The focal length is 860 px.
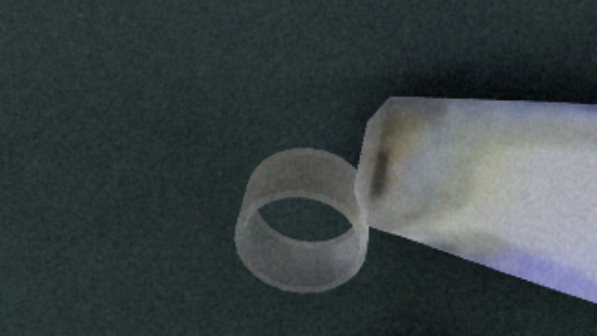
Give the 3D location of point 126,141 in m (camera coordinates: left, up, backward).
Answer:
(0.021, 0.003, -0.110)

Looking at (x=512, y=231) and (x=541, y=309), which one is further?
(x=541, y=309)

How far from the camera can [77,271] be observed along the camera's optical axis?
12.3 cm

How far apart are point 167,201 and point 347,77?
0.100 ft

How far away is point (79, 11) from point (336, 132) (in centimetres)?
3.2

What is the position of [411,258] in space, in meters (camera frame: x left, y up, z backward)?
(-0.015, -0.012, -0.115)

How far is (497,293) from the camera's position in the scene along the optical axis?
0.385 ft

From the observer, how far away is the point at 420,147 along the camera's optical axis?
91mm

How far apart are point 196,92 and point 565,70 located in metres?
0.04

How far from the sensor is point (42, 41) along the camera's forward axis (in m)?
0.10

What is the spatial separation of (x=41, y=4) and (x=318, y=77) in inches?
1.24

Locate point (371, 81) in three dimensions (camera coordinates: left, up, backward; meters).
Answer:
(-0.009, 0.010, -0.101)

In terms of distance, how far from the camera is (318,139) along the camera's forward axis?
0.349 feet

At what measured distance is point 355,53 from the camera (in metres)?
0.10

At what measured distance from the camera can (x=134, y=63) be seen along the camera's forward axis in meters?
0.10

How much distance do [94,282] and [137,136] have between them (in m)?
0.03

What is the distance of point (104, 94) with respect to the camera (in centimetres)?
10.6

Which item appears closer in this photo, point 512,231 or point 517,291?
point 512,231

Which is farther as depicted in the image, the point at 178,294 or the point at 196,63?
the point at 178,294

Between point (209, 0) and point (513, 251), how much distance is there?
44mm

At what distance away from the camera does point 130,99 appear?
106mm
